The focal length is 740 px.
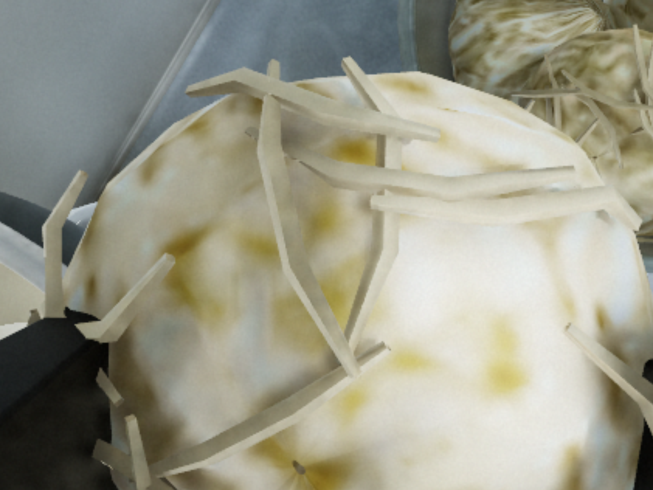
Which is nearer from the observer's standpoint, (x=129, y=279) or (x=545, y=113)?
(x=129, y=279)

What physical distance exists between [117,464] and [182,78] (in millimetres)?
363

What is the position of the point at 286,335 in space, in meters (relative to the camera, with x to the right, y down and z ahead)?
(-0.004, 0.010, 0.078)

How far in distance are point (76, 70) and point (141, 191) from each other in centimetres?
29.2

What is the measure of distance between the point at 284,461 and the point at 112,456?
2.0 cm

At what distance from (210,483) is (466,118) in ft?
0.163

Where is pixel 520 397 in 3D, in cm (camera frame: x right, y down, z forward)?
(2.0, 1.6, 7.6)

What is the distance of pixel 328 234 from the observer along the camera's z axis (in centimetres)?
7.6

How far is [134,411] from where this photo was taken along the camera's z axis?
3.39 inches

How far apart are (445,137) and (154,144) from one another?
3.6 cm

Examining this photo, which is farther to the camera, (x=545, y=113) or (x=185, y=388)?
(x=545, y=113)

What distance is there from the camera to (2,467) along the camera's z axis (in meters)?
0.065

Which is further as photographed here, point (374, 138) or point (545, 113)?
point (545, 113)

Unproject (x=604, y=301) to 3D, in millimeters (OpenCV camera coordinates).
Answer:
(30, 6, 80)

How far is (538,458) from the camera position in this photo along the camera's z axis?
0.253 ft

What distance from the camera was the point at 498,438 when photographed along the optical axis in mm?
77

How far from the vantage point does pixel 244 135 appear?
3.25 inches

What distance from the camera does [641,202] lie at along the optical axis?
0.835 feet

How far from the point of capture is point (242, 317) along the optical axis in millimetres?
79

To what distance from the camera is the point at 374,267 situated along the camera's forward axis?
0.073 metres

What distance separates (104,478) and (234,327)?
0.091ft
